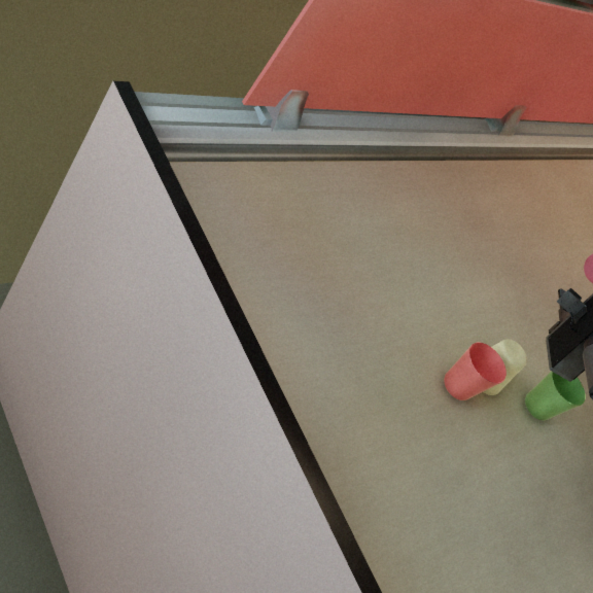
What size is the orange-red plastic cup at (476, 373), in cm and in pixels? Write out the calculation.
Physical size ≈ 10.3 cm
Endpoints: (453, 397), (497, 353)
Size in the image = √((497 - 453)² + (397 - 353)²) = 62 px
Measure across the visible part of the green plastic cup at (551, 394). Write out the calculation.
Physical size ≈ 10.2 cm
Endpoints: (526, 405), (580, 382)
Size in the image = √((580 - 526)² + (405 - 382)²) = 59 px
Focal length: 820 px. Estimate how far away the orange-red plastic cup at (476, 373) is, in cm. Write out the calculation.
Distance from the camera = focal length × physical size / size in the image = 820 × 10.3 / 62 = 136.2 cm
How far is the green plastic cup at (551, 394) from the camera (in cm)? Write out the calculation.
Distance from the camera = focal length × physical size / size in the image = 820 × 10.2 / 59 = 141.8 cm
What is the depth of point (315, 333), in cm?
127.3
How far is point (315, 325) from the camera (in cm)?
128.2
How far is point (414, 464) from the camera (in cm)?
123.0
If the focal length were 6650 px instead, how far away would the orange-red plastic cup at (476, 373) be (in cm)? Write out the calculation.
Distance from the camera = focal length × physical size / size in the image = 6650 × 10.3 / 62 = 1104.8 cm
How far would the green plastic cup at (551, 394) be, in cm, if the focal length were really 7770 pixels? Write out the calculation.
Distance from the camera = focal length × physical size / size in the image = 7770 × 10.2 / 59 = 1343.3 cm
